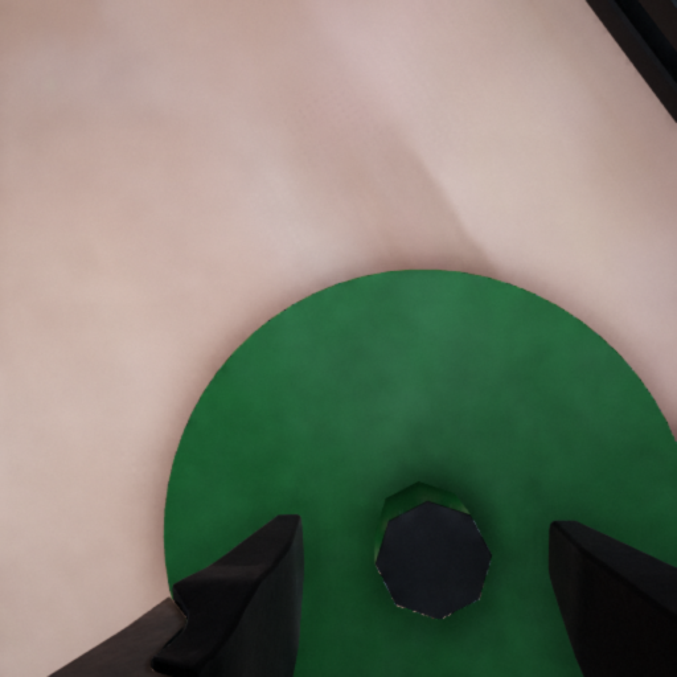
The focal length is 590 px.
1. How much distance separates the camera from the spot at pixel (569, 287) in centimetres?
12.8
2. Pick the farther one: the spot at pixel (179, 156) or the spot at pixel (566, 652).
spot at pixel (179, 156)
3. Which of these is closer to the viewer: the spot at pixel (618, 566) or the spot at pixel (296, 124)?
spot at pixel (618, 566)
